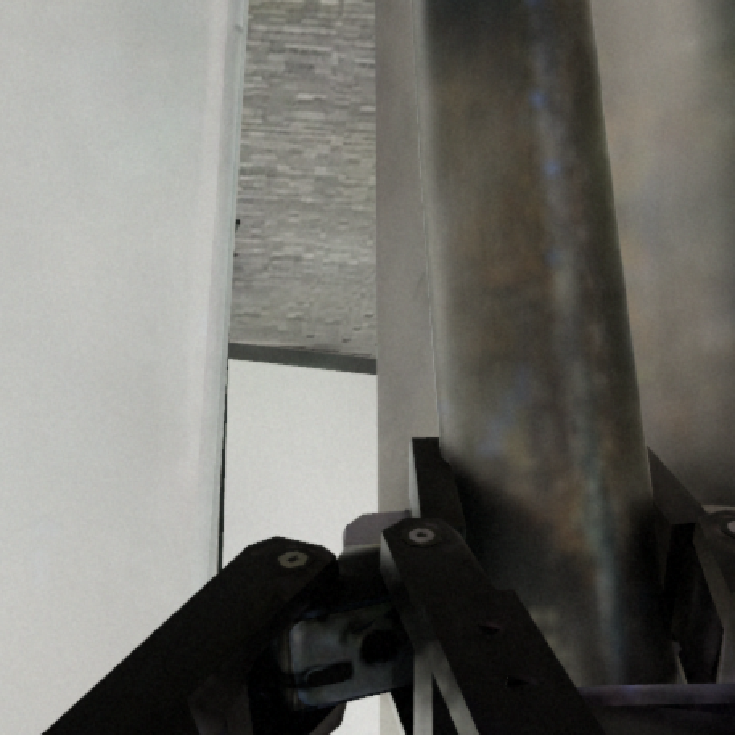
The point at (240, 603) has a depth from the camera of 10.6 centimeters.
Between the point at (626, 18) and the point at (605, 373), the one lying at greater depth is the point at (626, 18).
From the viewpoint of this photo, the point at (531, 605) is 13.6 centimeters away.
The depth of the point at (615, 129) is 20.9 centimeters.
